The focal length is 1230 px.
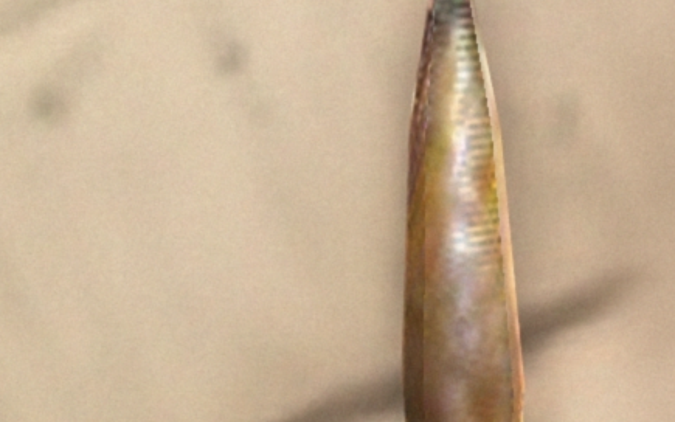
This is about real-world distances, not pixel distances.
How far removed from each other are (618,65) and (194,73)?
0.05 metres

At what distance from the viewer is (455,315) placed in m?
0.12

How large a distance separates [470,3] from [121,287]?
0.06 metres

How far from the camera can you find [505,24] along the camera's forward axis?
144 mm

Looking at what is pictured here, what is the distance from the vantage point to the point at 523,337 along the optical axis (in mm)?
152

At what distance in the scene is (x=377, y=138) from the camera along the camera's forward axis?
0.477ft

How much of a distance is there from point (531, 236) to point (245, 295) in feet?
0.12

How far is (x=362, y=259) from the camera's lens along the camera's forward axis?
0.15 meters

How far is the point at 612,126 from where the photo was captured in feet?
0.48

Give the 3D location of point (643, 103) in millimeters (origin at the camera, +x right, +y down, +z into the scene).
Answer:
(37, -13, 148)

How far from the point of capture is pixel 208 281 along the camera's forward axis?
0.481ft

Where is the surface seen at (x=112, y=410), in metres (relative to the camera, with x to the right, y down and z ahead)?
(-0.027, 0.024, 0.148)

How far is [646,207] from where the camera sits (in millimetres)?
150

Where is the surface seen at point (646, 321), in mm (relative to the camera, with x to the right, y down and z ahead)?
(39, 14, 153)

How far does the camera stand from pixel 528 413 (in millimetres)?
154
